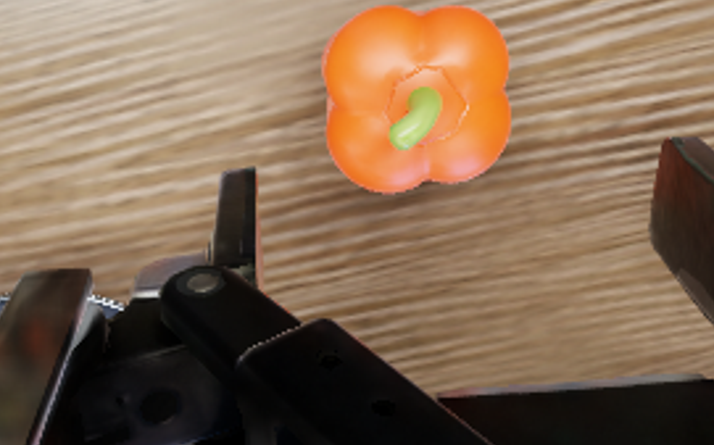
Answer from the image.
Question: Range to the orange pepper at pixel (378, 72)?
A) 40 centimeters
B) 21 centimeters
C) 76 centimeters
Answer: B

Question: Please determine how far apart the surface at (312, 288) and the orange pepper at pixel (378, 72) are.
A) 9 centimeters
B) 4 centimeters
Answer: A

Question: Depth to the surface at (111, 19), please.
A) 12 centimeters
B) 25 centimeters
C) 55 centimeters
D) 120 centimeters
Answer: B

